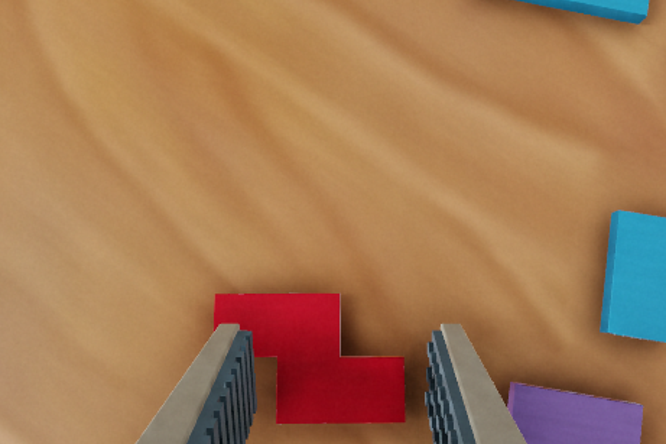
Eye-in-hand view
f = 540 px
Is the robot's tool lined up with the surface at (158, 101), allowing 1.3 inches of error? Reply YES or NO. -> NO
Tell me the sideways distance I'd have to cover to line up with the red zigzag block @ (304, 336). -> left 0.3 inches
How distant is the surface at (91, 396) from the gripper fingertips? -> 2.4 inches
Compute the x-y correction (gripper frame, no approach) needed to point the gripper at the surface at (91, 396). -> left 2.4 inches, then down 0.5 inches
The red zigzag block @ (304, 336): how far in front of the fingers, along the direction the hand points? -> 0.4 inches
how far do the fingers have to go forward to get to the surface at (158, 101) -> 1.6 inches
